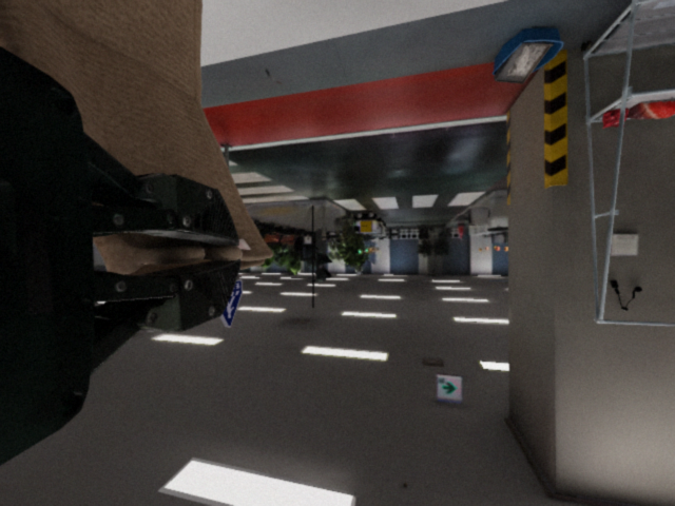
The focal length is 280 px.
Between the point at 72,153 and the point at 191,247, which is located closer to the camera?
the point at 72,153

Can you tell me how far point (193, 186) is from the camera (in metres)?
0.135

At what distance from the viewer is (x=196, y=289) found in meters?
0.136

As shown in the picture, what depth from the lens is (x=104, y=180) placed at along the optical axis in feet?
0.317

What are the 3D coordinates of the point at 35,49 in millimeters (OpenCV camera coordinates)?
(-171, -116, 160)

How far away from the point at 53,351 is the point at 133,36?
0.296m

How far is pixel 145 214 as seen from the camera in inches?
4.13

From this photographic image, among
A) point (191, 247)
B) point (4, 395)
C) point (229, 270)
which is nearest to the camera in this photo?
point (4, 395)

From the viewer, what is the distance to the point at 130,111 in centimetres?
21.4

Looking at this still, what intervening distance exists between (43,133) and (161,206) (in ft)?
0.182

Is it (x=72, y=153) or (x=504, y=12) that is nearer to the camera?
(x=72, y=153)

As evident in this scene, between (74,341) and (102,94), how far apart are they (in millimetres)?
217

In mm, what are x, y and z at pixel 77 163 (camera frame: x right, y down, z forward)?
(-62, -21, 67)

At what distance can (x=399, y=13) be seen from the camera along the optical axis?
1.444 feet

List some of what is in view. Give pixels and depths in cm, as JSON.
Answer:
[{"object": "rack", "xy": [630, 42], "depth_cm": 127.7}]

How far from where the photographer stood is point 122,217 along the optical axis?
0.095 metres

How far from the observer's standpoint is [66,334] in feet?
0.211

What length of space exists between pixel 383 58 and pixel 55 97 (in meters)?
2.053
